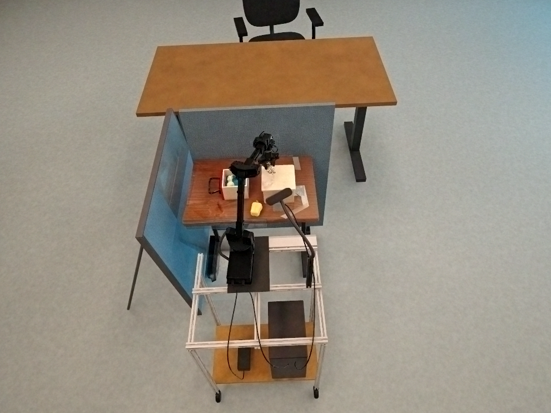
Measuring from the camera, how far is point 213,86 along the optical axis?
233.0 cm

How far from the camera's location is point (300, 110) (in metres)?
1.721

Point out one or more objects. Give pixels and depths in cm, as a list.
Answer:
- drawer [225,192]: 172.8 cm

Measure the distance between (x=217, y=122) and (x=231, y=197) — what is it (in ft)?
1.158

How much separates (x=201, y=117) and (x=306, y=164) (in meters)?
0.552

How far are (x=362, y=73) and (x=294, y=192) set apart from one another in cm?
105.2

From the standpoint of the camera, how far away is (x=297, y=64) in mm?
2453

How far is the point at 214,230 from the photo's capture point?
93.40 inches

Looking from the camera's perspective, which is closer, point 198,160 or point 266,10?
point 198,160

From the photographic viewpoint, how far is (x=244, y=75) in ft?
7.854

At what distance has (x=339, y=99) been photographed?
2.205 m

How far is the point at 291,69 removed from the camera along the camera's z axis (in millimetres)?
2415

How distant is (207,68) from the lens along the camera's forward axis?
8.074ft

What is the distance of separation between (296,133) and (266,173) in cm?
26.4

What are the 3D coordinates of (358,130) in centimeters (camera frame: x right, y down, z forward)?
(60.6, -55.0, 277.2)

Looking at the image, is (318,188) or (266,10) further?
(266,10)

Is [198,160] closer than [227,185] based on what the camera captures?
No

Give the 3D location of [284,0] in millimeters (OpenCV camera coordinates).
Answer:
(71, -1637, 3030)
